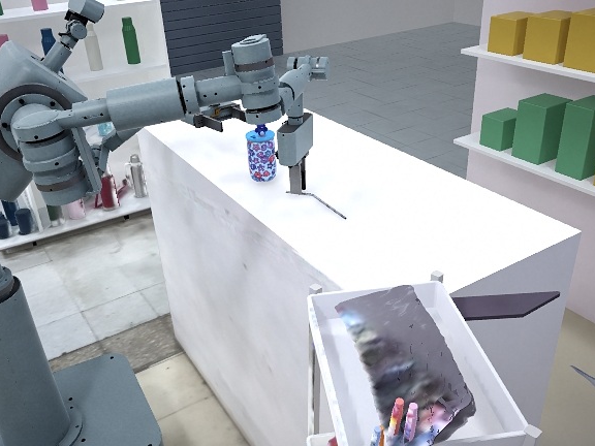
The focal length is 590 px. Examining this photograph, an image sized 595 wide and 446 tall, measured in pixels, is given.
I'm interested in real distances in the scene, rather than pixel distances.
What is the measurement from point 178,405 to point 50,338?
791 millimetres

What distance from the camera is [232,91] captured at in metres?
1.016

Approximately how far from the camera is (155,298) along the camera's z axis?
113.53 inches

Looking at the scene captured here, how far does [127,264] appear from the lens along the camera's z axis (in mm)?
3176

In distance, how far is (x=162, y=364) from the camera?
2461 mm

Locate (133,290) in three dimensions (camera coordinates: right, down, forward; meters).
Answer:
(-0.826, 0.341, 2.956)

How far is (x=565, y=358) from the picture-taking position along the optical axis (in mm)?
2383

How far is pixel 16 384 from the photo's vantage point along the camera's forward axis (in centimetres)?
151.4

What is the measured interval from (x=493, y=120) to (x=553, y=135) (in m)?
0.254

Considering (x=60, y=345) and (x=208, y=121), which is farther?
(x=60, y=345)

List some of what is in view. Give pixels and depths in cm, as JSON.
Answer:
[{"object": "blue printed tumbler", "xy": [259, 170], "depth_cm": 157.6}]

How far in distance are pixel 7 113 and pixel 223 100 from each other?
1.511 ft

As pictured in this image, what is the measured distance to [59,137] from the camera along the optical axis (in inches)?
39.84

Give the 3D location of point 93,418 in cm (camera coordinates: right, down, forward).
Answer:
(-60.8, 58.3, 174.7)

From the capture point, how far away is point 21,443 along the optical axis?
1595 mm

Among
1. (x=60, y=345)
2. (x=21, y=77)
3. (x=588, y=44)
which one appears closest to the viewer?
(x=21, y=77)

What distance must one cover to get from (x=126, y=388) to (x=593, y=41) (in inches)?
76.08

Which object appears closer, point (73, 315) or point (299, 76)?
point (299, 76)
